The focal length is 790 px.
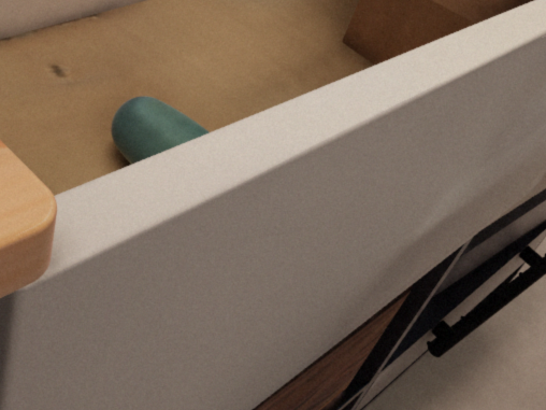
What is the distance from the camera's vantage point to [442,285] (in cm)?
63.1

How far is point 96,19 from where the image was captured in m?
0.328

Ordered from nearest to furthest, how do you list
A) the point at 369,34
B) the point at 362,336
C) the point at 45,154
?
1. the point at 45,154
2. the point at 369,34
3. the point at 362,336

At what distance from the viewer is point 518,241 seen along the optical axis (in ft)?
2.404

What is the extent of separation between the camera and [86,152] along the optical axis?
0.265m

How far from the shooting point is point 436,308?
0.636 metres

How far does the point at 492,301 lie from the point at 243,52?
1.356 feet

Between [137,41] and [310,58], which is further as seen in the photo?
[310,58]

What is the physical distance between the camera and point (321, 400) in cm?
50.5

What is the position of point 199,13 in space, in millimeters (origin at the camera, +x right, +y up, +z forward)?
(-33, 85, 350)

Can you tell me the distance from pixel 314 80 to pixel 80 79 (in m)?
0.098

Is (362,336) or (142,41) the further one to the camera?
(362,336)

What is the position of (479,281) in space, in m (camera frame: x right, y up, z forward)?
(0.178, -0.066, 0.676)

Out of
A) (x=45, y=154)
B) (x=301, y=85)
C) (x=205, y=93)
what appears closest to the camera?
(x=45, y=154)

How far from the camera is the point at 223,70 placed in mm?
320

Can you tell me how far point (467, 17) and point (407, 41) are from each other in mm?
29

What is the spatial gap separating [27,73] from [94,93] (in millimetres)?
26

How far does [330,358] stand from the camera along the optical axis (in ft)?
1.422

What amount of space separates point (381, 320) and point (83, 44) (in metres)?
0.249

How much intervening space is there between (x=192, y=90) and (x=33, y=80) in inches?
2.32

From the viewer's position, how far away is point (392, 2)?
335 mm

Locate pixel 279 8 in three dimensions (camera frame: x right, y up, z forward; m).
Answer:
(0.003, 0.093, 0.371)

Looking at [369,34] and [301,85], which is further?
[369,34]
